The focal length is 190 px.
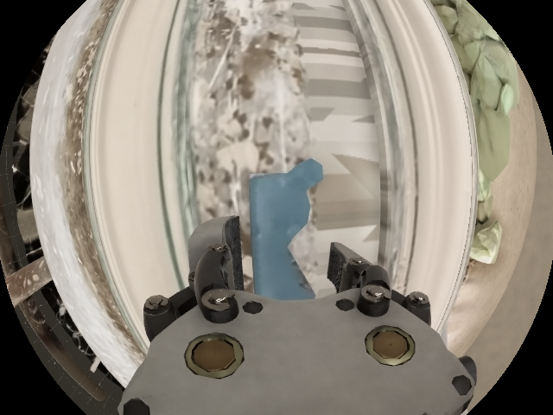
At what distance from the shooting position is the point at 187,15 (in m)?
0.09

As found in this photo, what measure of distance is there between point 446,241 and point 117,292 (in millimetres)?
308

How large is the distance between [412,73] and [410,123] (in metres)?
0.04

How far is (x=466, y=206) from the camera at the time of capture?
0.11 m

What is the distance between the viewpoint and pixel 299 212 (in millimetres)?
132

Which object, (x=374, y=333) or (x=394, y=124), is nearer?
(x=374, y=333)

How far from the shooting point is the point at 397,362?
2.5 centimetres

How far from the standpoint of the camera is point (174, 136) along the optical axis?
0.366 feet

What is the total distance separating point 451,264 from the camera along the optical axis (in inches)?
4.69

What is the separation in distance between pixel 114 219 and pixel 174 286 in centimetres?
6.9

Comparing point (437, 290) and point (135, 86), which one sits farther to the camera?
point (437, 290)

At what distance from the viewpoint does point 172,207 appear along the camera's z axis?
0.12 meters

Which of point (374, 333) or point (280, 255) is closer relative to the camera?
point (374, 333)

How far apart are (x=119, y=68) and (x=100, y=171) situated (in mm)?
80

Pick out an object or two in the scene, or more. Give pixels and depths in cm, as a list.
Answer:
- pale green bag [481,245]: 81.7 cm
- blue flat scraper [279,207]: 13.1 cm

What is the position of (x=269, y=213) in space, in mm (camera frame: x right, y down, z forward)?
(-5, 4, 132)

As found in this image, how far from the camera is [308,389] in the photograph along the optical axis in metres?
0.02

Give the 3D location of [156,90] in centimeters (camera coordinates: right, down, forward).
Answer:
(-8.6, -8.4, 10.3)
